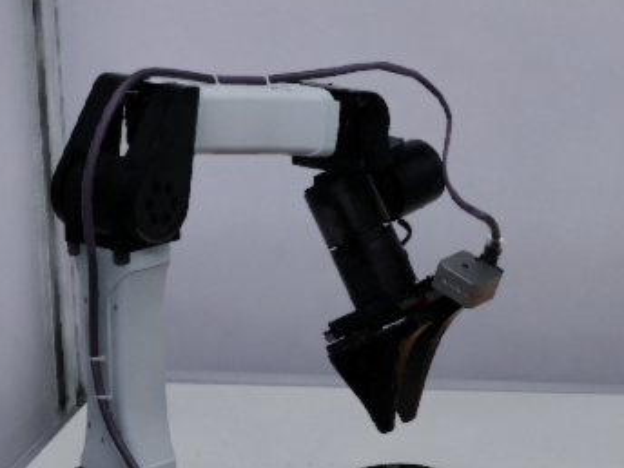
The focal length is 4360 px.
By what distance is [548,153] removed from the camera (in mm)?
4098

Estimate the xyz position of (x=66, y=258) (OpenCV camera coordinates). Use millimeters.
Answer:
(-238, 24, 4219)

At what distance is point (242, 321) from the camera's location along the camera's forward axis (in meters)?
4.227

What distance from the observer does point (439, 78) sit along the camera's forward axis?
410.5 centimetres

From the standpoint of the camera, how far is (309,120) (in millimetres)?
3495

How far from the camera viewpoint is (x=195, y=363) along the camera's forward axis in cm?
425.2

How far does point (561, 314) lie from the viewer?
4.139 m

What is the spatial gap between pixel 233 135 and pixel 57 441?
2.300ft

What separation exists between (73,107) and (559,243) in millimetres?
492

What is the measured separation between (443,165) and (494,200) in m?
0.575

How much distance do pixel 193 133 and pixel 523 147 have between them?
0.785 meters

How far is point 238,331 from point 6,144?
0.301 metres

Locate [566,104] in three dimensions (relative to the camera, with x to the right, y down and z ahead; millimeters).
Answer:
(239, -122, 4079)

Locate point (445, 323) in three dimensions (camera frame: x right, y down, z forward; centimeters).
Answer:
(11.0, 7.4, 358.9)

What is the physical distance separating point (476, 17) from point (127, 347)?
80.8 cm

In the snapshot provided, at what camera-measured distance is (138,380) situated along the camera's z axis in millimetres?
3400

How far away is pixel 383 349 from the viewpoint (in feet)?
11.730

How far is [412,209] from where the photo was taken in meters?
3.617
